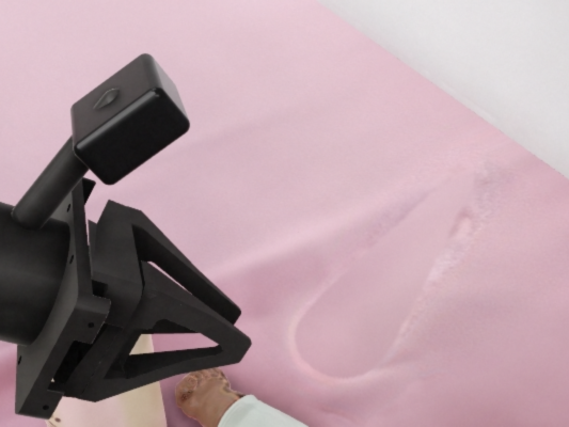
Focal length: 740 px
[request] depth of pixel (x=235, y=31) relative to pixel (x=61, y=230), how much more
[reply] Around 0.698 metres.
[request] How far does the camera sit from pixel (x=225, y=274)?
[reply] Around 0.658 metres.
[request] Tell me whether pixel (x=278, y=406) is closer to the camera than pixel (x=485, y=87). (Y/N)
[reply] Y.
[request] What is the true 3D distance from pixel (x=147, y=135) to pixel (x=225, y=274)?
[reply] Around 0.389 metres.
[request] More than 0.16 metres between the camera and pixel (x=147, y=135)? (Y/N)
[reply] Y.
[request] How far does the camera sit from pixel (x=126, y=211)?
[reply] Around 0.346 metres.
